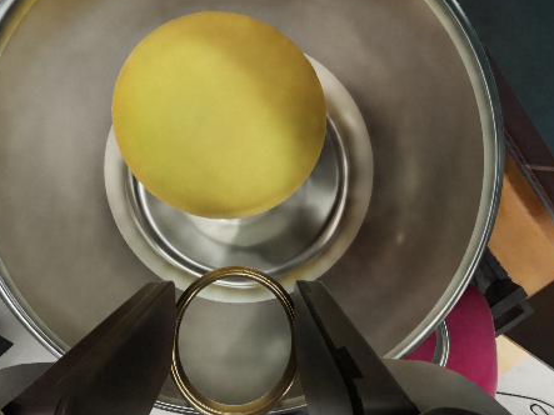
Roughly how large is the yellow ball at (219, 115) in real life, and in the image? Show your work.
Actual size ≈ 5.2 cm
Opposite edges: (112, 115), (326, 115)
Size in pixels = 326 - 112 = 214 px
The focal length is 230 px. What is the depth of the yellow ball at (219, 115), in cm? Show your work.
Distance from the camera = focal length × actual size / size in pixels = 230 × 5.2 / 214 = 5.6 cm
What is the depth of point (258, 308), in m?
0.116
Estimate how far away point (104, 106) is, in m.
0.085
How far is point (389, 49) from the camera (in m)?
0.064
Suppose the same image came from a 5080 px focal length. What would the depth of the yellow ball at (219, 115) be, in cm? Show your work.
Distance from the camera = focal length × actual size / size in pixels = 5080 × 5.2 / 214 = 123.4 cm
